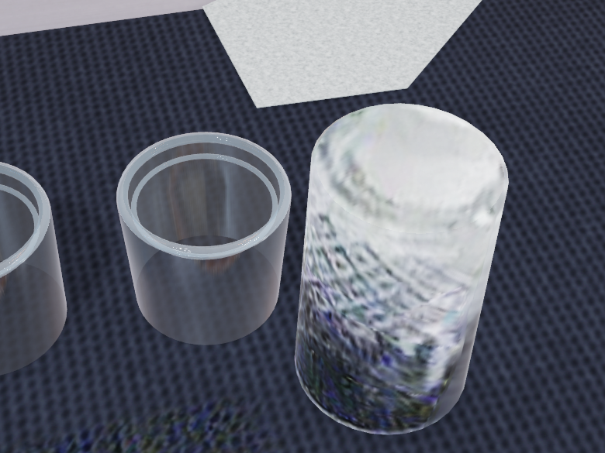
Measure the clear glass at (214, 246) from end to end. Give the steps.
Actual span ≈ 11.2 cm
Edges: (190, 133), (234, 340)
Apparent span = sqrt((234 - 190)^2 + (340 - 133)^2) = 212 px
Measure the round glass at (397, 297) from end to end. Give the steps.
Actual span ≈ 16.4 cm
Edges: (385, 434), (415, 104)
Apparent span = sqrt((415 - 385)^2 + (434 - 104)^2) = 331 px
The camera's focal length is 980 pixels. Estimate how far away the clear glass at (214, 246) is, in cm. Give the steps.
Distance from the camera = focal length * actual span / apparent span = 980 * 11.2 / 212 = 51.8 cm
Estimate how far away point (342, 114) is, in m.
0.657
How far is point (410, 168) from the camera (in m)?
0.413
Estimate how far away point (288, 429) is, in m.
0.493
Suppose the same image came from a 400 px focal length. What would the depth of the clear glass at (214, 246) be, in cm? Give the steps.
Distance from the camera = focal length * actual span / apparent span = 400 * 11.2 / 212 = 21.1 cm
